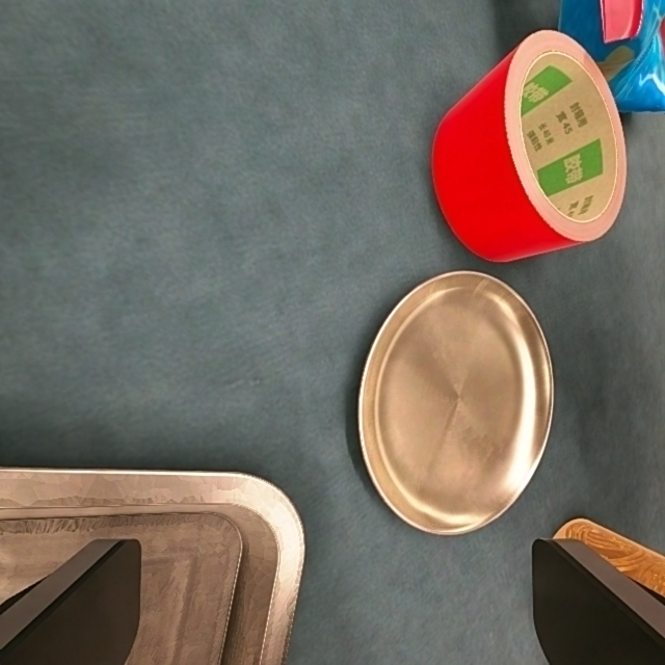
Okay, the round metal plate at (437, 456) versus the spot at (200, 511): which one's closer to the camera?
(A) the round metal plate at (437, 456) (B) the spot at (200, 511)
B
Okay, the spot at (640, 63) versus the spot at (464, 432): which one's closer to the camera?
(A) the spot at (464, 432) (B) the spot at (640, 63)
A
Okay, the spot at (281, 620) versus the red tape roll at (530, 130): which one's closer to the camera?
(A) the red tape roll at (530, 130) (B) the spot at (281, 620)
B
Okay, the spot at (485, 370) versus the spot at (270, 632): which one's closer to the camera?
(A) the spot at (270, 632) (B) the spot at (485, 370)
A
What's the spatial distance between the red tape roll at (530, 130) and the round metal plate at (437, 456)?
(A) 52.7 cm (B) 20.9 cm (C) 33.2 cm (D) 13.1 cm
B
